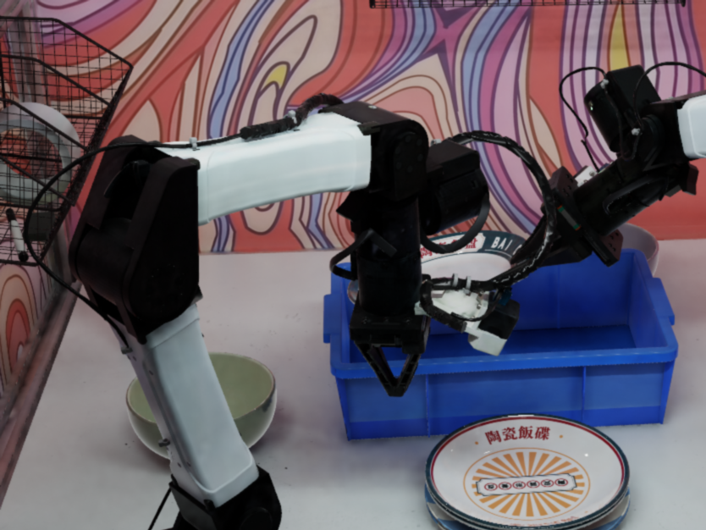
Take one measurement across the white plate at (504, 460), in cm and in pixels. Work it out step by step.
True span ~ 20.0 cm
Edges: (424, 472), (629, 472)
Span in pixels = 629 - 424 = 205 px
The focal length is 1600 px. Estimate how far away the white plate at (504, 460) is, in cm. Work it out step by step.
Distance = focal length * true span / span in pixels = 1600 * 20.0 / 205 = 156.1 cm
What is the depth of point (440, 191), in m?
1.410
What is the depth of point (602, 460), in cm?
159.8
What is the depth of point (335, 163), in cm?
130.9
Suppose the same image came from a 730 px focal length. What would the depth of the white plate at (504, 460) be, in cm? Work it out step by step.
Distance = focal length * true span / span in pixels = 730 * 20.0 / 205 = 71.2 cm
